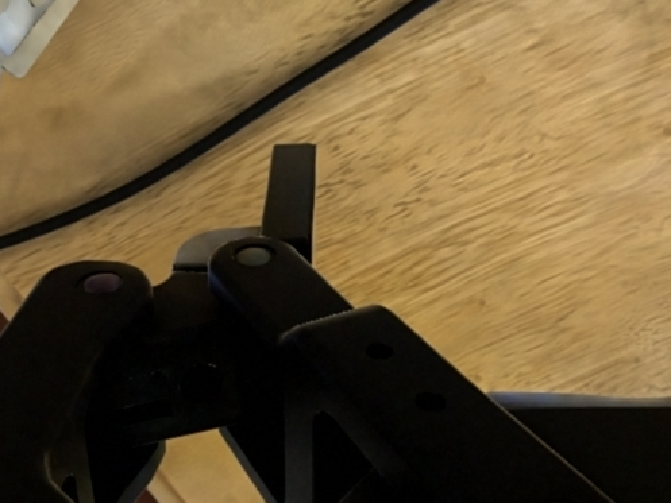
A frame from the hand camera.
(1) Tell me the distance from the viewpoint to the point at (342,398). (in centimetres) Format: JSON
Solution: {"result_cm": 9.3}
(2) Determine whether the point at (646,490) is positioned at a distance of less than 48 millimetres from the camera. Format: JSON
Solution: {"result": false}
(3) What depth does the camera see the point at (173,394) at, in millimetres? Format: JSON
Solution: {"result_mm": 120}
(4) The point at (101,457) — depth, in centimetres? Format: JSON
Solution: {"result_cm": 12.3}
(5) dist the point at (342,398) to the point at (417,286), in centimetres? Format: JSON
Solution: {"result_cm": 36.5}
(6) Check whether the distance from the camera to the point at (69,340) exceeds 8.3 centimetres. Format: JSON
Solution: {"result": true}
